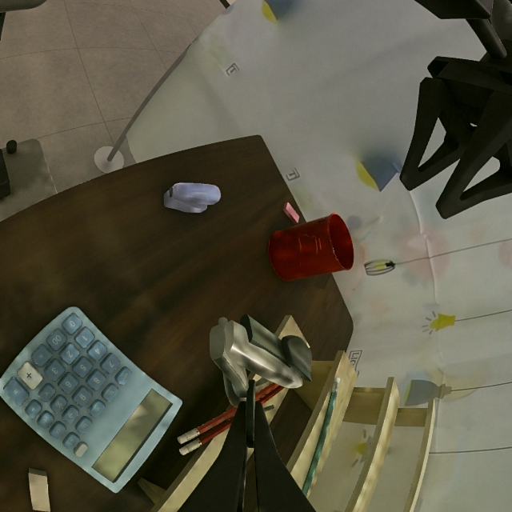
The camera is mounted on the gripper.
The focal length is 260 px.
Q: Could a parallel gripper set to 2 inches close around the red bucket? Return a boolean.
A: False
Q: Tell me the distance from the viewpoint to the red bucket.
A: About 15.3 inches
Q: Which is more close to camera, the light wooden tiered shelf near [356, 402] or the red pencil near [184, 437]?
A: The red pencil
